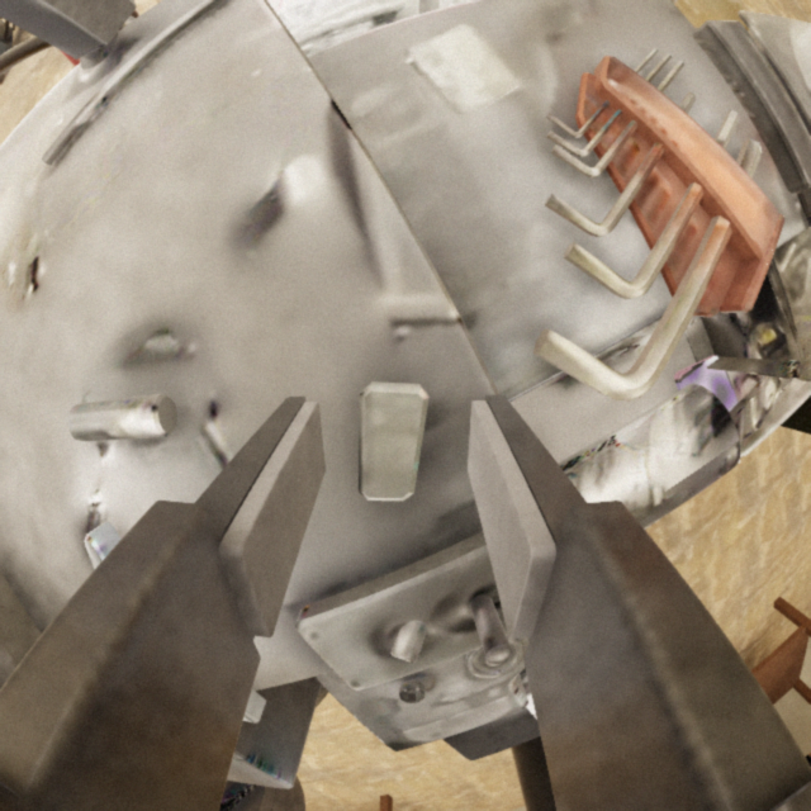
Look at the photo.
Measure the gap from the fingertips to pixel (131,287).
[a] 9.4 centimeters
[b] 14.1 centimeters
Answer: a
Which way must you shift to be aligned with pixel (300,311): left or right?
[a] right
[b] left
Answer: b
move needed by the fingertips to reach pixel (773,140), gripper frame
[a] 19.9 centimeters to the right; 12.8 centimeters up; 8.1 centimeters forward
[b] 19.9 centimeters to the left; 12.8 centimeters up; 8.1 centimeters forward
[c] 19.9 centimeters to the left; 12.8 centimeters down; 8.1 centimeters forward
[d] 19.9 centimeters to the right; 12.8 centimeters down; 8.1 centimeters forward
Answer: a
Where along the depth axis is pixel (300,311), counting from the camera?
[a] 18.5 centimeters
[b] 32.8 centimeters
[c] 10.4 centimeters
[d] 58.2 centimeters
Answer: c
